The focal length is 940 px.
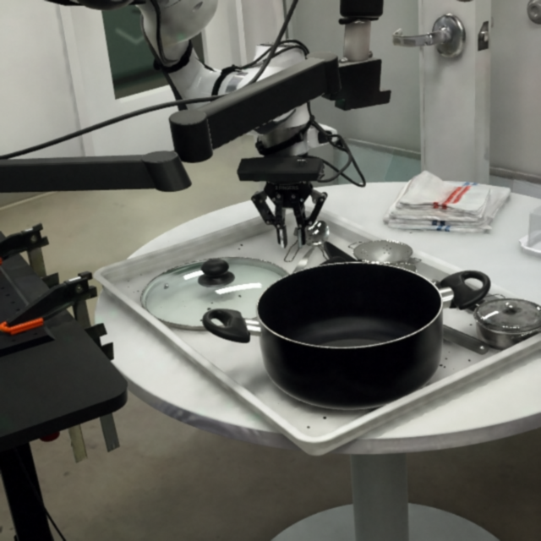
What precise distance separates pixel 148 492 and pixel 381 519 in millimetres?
723

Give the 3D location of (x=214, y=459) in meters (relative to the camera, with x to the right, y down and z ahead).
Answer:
(-0.139, 0.468, 2.319)

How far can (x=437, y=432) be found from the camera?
1.136m

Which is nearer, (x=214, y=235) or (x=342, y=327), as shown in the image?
(x=342, y=327)

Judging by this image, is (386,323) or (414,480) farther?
(414,480)

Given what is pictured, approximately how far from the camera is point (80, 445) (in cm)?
146.1

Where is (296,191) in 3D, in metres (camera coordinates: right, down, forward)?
(0.044, -0.134, 1.591)

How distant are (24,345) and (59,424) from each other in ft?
0.530

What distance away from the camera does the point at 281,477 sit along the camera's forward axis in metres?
2.231

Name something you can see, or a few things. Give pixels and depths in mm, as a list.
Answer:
- folded towel (434,202): 1671 mm
- steel colander (394,254): 1563 mm
- black pot (379,314): 1357 mm

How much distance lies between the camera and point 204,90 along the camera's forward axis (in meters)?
1.464

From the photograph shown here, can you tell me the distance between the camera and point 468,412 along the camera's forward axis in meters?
1.167

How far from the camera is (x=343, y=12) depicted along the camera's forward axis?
2.341ft

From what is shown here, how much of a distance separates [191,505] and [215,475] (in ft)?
0.387

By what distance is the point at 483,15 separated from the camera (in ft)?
6.319

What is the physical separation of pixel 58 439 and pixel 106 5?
1583mm

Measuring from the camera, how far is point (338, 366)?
1.132 m

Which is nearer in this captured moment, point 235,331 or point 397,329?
point 235,331
